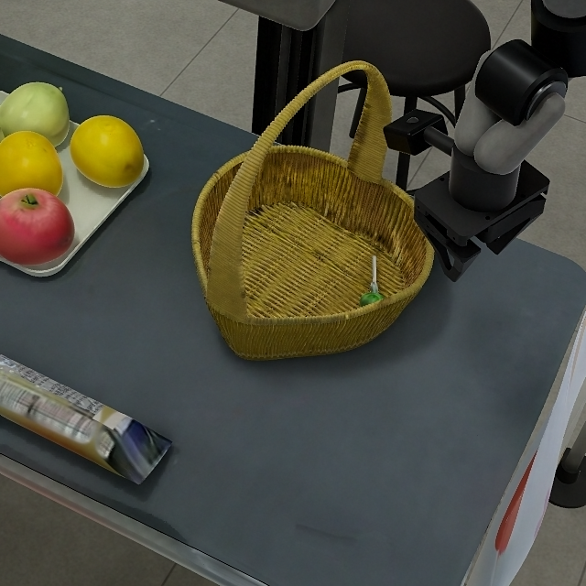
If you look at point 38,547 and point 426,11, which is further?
point 426,11

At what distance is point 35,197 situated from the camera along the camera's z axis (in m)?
1.19

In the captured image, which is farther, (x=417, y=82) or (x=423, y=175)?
(x=423, y=175)

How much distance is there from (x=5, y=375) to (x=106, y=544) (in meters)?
0.81

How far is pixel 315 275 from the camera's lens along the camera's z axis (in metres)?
1.24

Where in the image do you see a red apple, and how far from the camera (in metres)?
(37,224), 1.173 metres

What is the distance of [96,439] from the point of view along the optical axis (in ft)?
3.43

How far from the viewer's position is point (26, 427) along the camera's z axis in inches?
42.15

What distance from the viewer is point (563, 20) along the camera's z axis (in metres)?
0.84

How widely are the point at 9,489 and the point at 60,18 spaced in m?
1.27

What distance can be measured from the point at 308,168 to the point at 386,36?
78.0 centimetres

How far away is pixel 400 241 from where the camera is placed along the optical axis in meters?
1.24

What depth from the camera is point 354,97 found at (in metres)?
2.57

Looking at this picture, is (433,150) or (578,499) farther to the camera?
(433,150)

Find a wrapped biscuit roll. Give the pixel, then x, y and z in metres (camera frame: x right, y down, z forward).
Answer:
(80, 430), at (-0.199, 0.129, 1.048)

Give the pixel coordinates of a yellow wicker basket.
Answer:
(284,292)

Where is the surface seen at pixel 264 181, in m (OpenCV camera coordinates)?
(-0.033, -0.128, 1.286)

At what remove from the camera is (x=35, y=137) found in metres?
1.25

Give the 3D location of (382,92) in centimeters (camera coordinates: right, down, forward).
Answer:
(9.0, -20.2, 112.9)

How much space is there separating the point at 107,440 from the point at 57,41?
1.77 metres
